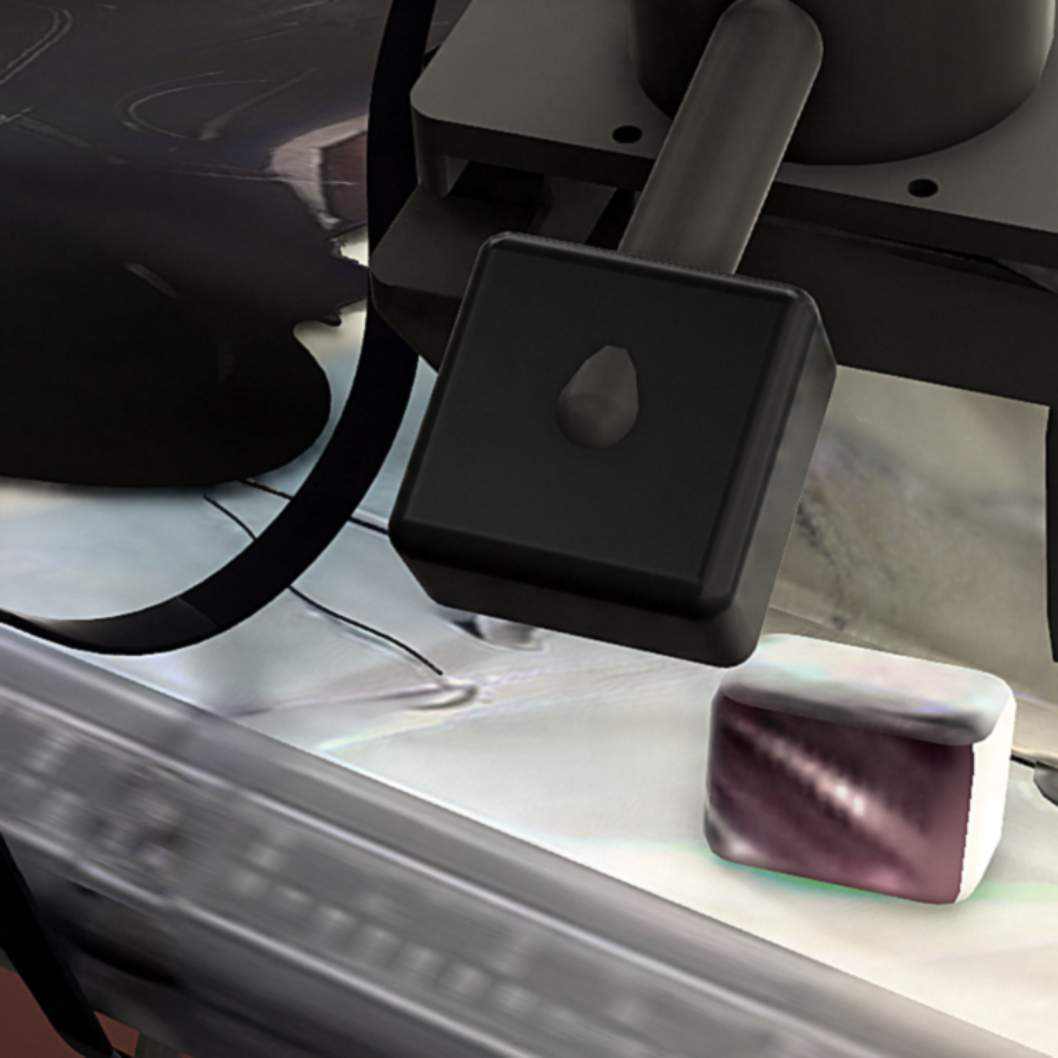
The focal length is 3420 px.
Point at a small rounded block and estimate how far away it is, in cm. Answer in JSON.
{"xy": [890, 726], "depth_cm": 55.2}
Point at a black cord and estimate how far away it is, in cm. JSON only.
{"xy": [386, 408], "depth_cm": 62.7}
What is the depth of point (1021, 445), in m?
0.624
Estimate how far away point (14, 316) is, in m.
0.768
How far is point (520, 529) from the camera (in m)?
0.386
